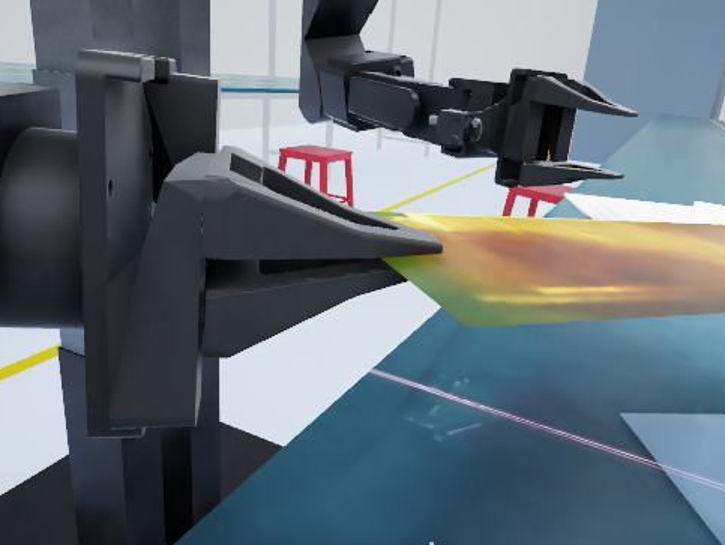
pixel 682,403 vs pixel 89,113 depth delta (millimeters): 170
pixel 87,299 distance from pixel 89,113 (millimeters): 45
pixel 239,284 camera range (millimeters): 157
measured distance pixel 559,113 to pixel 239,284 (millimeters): 420
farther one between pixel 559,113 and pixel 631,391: pixel 559,113
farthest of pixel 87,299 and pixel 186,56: pixel 186,56
